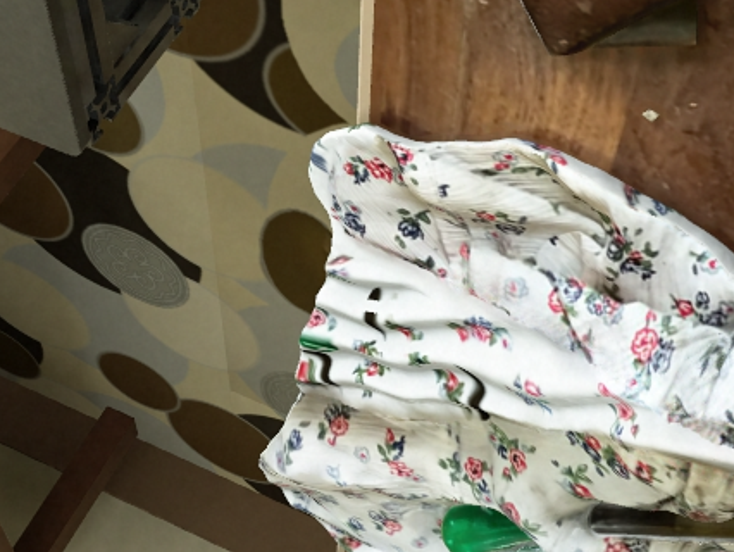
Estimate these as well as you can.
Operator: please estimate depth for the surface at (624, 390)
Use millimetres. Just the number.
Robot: 434
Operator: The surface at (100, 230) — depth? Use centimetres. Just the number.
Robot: 157.3
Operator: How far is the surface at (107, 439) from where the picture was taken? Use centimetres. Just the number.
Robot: 195.4
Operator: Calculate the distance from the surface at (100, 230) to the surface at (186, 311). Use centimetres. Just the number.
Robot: 15.4
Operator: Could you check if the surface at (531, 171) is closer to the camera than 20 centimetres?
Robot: no
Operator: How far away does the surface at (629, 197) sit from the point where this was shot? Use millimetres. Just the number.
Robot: 411
